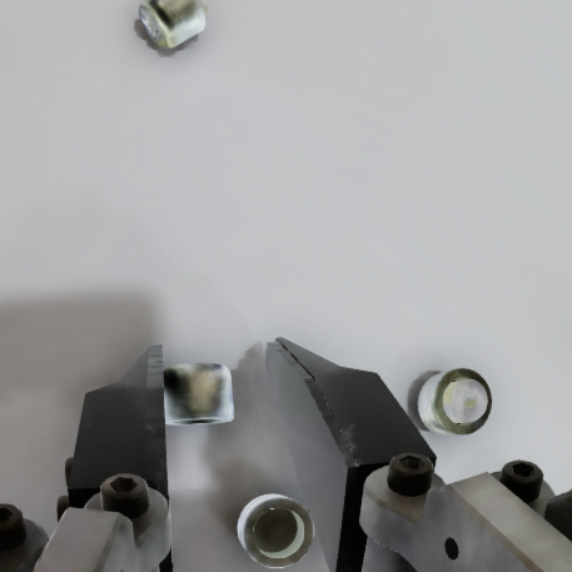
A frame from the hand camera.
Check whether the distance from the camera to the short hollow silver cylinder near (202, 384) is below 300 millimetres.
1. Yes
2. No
1
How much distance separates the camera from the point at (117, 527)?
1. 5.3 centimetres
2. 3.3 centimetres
1
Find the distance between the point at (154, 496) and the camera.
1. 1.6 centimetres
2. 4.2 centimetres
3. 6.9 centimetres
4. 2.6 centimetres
3
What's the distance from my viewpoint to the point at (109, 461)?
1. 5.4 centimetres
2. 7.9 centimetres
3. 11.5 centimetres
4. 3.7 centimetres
2
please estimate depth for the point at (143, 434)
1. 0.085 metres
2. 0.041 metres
1
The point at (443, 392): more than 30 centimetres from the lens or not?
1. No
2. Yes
1
